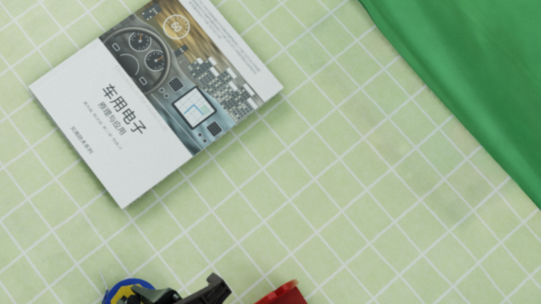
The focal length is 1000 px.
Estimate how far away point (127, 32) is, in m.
1.201
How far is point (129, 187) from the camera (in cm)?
113.2
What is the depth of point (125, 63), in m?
1.187
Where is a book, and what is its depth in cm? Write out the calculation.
Location: (172, 100)
Edges: (75, 148), (234, 29)
Size in pixels = sqrt((234 - 75)**2 + (148 - 29)**2) = 199 px
Real size ~ 23.8 cm
Distance from the camera = focal length * real size / size in pixels = 1000 * 23.8 / 199 = 119.6 cm
